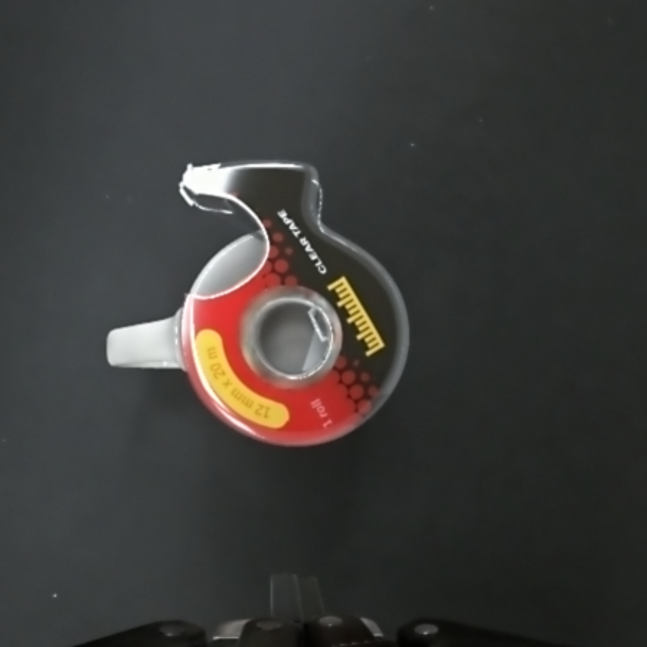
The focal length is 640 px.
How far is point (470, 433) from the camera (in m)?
0.325
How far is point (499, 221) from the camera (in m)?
0.337
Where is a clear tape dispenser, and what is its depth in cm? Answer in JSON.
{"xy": [323, 412], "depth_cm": 18.5}
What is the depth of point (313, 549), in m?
0.319
